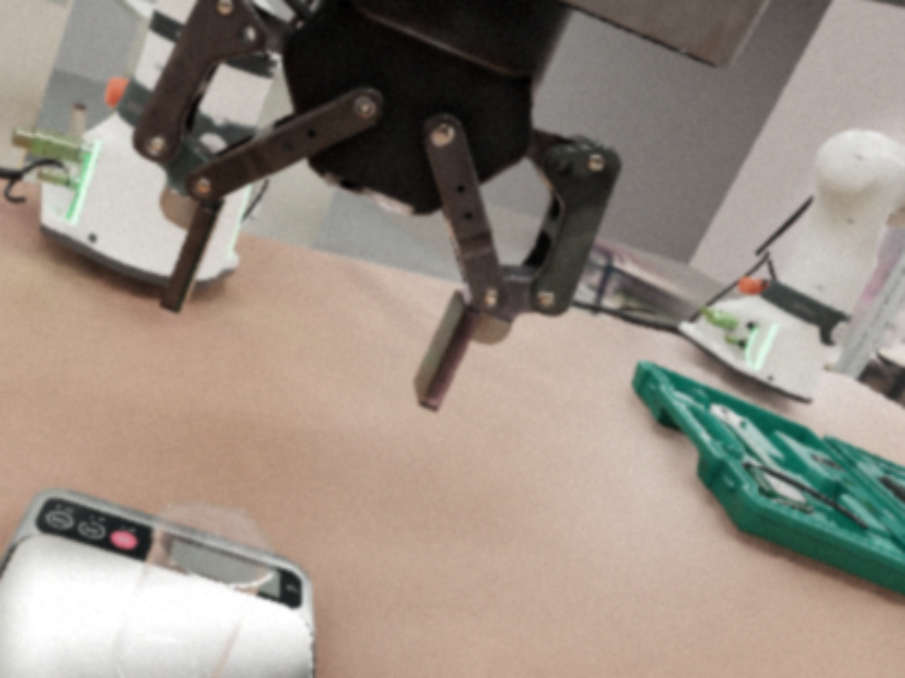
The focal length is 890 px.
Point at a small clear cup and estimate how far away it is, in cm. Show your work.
Pixel: (175, 609)
Edges: (135, 587), (244, 621)
Span in pixels = √((244 − 135)² + (621 − 587)²) = 114 px
True span ≈ 4.2 cm
Distance = focal length × true span ÷ span in pixels = 890 × 4.2 ÷ 114 = 32.8 cm
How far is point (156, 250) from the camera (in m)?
0.749
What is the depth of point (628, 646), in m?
0.558
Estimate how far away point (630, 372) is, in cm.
120.0
